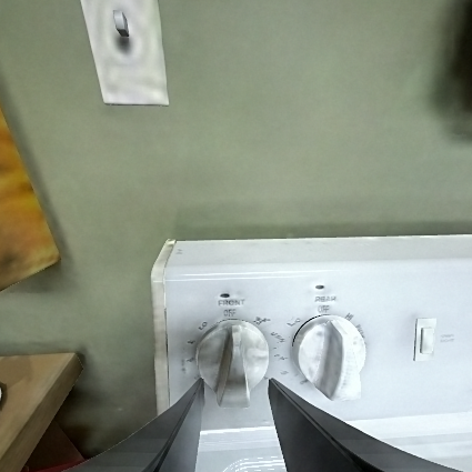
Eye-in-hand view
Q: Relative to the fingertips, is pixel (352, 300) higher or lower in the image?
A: higher
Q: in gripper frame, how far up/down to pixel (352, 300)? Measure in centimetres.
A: up 2.4
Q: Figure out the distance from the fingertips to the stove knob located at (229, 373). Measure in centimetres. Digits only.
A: 0.8
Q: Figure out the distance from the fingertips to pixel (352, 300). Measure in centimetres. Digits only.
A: 10.5
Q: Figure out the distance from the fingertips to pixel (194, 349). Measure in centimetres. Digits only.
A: 4.3
